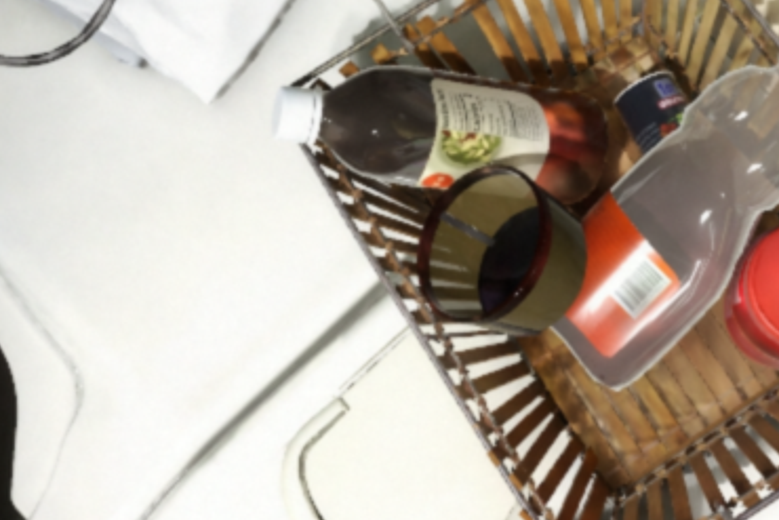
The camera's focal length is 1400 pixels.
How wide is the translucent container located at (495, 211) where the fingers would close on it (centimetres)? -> About 9.5 cm
